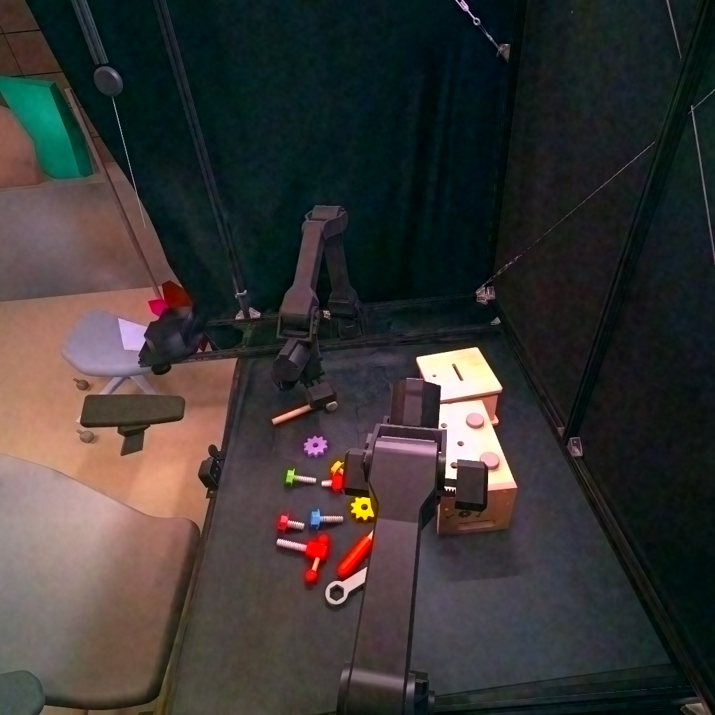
Estimate depth: the spot at pixel (535,11). In cm, please. Tell me briefly.

92.8 cm.

Give me the range from the camera to the wrench @ (355,581). In cm, please. Tell me briefly.

The depth is 76.5 cm.

What is the direct line distance between the spot at pixel (165,200) and the wrench @ (355,581)? In cm, please. Tell me briefly.

Straight line: 111.3 cm.

What is the true 3D distance from the spot at pixel (667,545) to the spot at pixel (535,11)? In cm, please. Tell me briefly.

It's about 102.3 cm.

Depth reading at the spot at pixel (667,545)? In cm, please. Tell me briefly.

It's roughly 67.5 cm from the lens.

please estimate depth for the spot at pixel (489,213)
In cm, please. Tell me briefly.

It's 126.3 cm away.

At what distance from the camera does the spot at pixel (357,301) appear? In cm, please. Tell me briefly.

120.8 cm or so.

